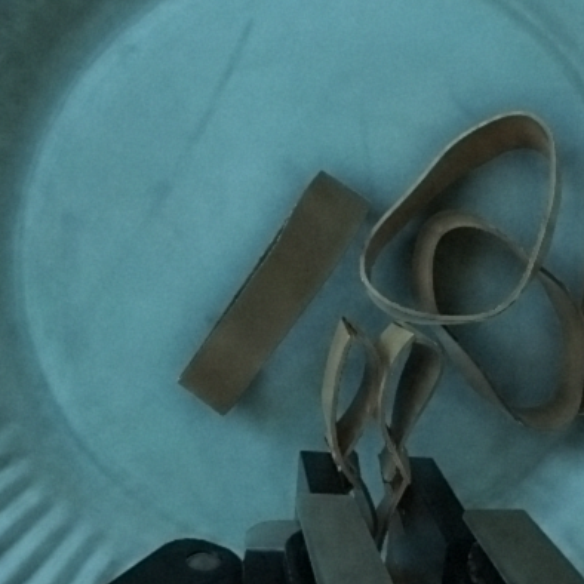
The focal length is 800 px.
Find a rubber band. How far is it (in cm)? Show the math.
Location: (226, 366)
Opposite edges: (203, 403), (348, 186)
Size in the image = sqrt((348 - 203)**2 + (403 - 186)**2) = 261 px
True size ~ 5.5 cm
Depth = focal length * true size / size in the image = 800 * 5.5 / 261 = 16.9 cm
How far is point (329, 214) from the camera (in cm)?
16.3
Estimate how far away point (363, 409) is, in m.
0.15
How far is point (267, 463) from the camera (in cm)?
19.3
